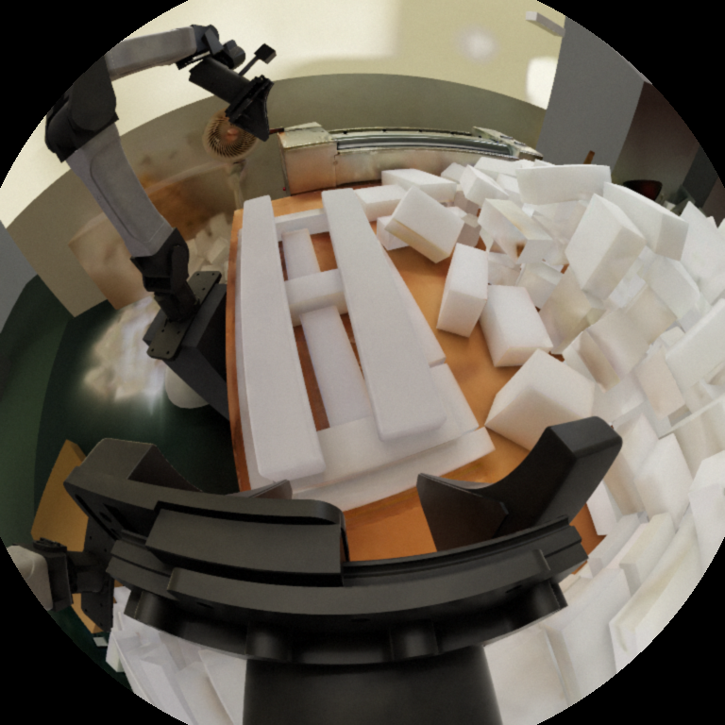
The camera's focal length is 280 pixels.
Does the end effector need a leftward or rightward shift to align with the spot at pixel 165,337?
left
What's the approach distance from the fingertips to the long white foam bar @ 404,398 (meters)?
approximately 0.106 m
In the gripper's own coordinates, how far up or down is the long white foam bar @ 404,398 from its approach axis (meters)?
down 0.012 m
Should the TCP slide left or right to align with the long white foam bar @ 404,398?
right
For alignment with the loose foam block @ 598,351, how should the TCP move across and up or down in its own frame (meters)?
right 0.259 m and up 0.043 m
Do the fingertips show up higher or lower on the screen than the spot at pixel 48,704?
higher
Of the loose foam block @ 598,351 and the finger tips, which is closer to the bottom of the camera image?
the finger tips
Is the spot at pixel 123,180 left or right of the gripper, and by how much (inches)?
left 10.9 in
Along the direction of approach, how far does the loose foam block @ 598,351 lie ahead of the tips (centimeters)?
approximately 8.0 cm
